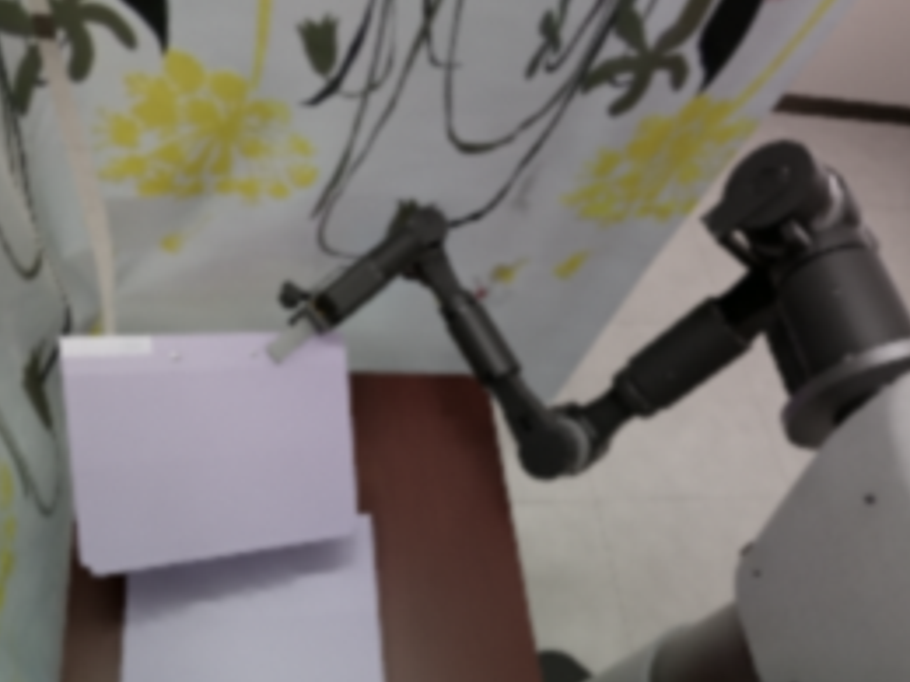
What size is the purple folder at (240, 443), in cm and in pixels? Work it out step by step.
Physical span ≈ 31.9 cm
Opposite edges: (70, 456), (353, 435)
Span in the image = √((353 − 70)² + (456 − 435)²) = 284 px
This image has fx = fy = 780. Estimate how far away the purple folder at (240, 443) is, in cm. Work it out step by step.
Depth = focal length × physical span ÷ span in the image = 780 × 31.9 ÷ 284 = 87.6 cm
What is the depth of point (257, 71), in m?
0.817
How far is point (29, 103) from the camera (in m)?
0.733
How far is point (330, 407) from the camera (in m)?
0.956
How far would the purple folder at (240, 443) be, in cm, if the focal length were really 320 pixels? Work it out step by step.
Depth = focal length × physical span ÷ span in the image = 320 × 31.9 ÷ 284 = 35.9 cm
